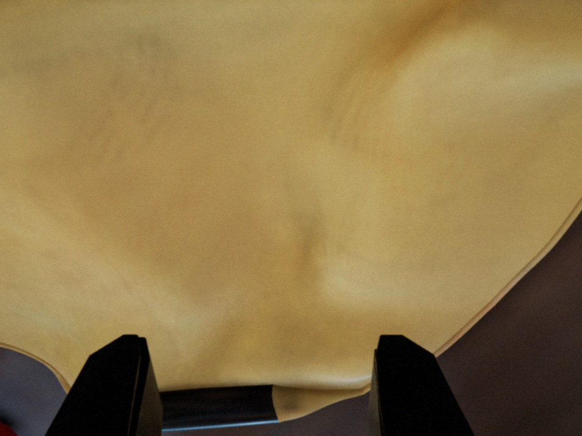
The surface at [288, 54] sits 16.8 centimetres from the camera.
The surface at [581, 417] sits 25.8 centimetres from the camera.
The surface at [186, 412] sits 23.0 centimetres from the camera.
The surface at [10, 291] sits 21.3 centimetres from the camera.
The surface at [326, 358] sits 21.3 centimetres from the camera.
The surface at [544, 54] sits 13.8 centimetres from the camera.
